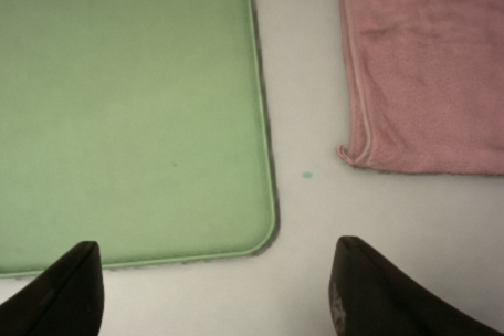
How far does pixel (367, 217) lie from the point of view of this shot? 40.0 cm
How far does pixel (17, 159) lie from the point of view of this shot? 39.1 cm
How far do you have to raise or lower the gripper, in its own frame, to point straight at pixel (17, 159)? Down by 7.2 cm
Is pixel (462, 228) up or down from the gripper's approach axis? Down
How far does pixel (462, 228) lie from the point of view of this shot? 40.3 cm
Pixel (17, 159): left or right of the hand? Left
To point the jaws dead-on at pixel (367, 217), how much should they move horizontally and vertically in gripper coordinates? Right by 13.8 cm; down by 12.2 cm
